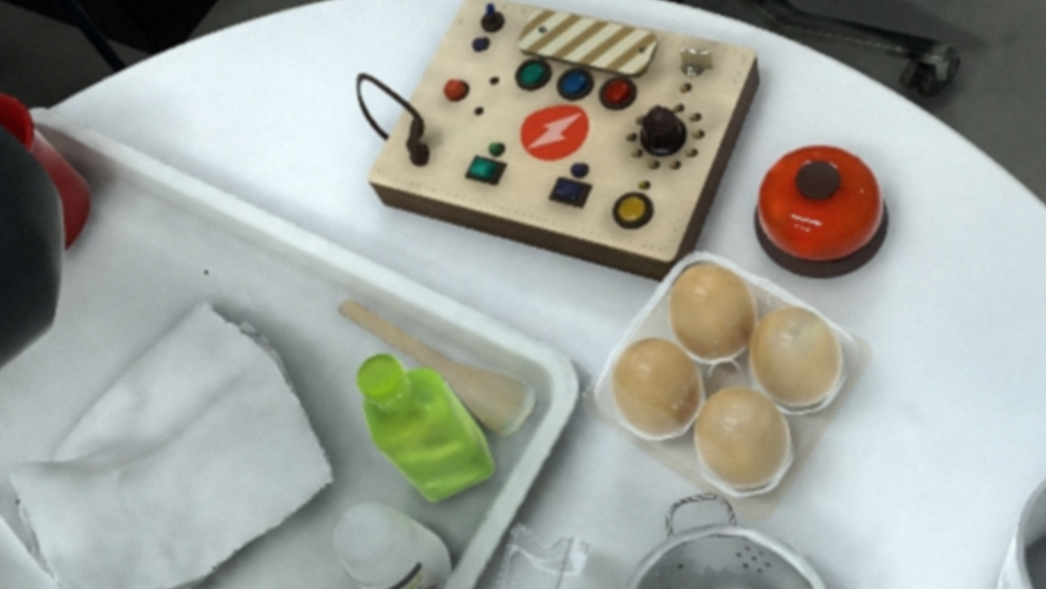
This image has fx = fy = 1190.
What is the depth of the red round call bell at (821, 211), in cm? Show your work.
Actual size ≈ 7.0 cm
Edges: (821, 145), (821, 278)
Size in pixels = 278 − 145 = 133 px
Distance = focal length × actual size / size in pixels = 1190 × 7.0 / 133 = 62.6 cm
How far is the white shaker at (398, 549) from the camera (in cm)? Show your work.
Actual size ≈ 4.0 cm
Edges: (361, 586), (423, 525)
Size in pixels = √((423 − 361)² + (586 − 525)²) = 87 px
Distance = focal length × actual size / size in pixels = 1190 × 4.0 / 87 = 54.7 cm
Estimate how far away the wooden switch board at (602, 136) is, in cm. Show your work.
Actual size ≈ 19.7 cm
Edges: (417, 85), (725, 170)
Size in pixels = √((725 − 417)² + (170 − 85)²) = 320 px
Distance = focal length × actual size / size in pixels = 1190 × 19.7 / 320 = 73.3 cm
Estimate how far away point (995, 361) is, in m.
0.590
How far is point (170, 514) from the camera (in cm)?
60.2
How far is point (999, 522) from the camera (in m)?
0.548
